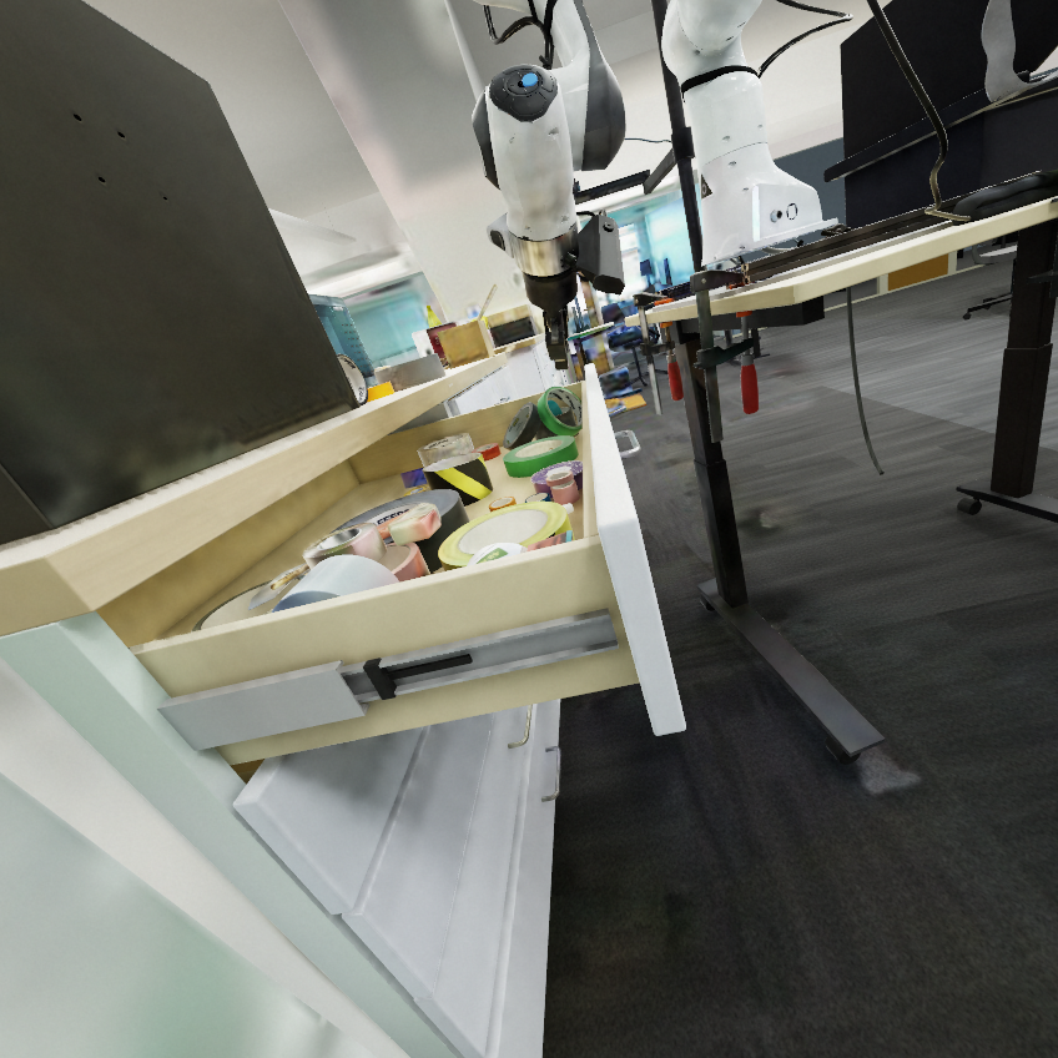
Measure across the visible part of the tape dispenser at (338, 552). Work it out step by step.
Real size ≈ 16.5 cm
Edge pixels: (277, 576), (440, 514)
Size in pixels = √((440 - 277)² + (576 - 514)²) = 174 px
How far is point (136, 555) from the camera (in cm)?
26.8
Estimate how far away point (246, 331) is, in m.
0.521
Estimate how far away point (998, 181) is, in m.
0.736
